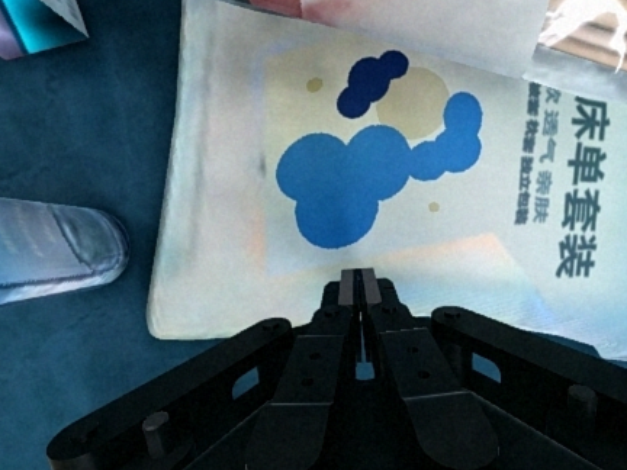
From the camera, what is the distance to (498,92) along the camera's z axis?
6.61 inches

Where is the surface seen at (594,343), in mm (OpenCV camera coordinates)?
(162, 62, 195)

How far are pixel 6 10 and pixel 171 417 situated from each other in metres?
0.22

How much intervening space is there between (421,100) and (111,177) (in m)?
0.18

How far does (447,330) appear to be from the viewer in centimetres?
9.8

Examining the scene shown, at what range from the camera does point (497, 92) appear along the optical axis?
0.17 metres

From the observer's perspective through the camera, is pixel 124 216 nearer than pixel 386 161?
No

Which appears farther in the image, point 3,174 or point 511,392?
point 3,174

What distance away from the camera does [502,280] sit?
17.3cm

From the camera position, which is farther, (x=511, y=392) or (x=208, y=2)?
(x=208, y=2)

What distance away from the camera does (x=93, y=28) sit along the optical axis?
0.744 ft

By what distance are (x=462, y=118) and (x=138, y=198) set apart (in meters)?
0.18

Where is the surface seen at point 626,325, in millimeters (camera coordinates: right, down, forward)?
(170, 49, 182)

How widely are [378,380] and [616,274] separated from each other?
17.3 cm

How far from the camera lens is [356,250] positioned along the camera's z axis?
0.17 m

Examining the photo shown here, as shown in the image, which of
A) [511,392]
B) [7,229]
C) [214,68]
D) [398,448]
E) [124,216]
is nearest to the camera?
[398,448]

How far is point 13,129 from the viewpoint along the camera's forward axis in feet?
0.75

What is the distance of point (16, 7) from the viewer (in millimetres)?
194

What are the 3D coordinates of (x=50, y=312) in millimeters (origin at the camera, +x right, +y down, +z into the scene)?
(-148, 44, 226)

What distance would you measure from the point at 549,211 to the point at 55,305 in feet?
0.90

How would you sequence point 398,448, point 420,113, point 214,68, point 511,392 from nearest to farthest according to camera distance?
1. point 398,448
2. point 511,392
3. point 420,113
4. point 214,68

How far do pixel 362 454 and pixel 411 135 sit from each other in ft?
0.46

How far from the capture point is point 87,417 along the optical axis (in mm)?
82
